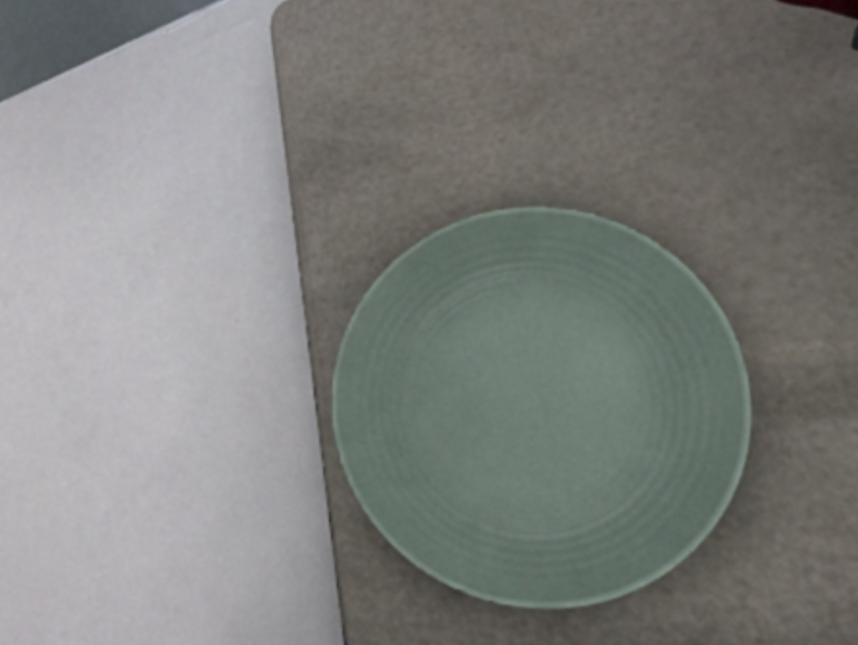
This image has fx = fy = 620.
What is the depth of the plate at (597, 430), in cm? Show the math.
Actual size ≈ 19.5 cm
Edges: (394, 261), (688, 555)
Size in pixels = sqrt((688 - 394)^2 + (555 - 261)^2) = 416 px
Distance = focal length * actual size / size in pixels = 620 * 19.5 / 416 = 29.1 cm
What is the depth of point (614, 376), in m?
0.312
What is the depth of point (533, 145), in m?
0.374
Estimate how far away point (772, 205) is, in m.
0.315
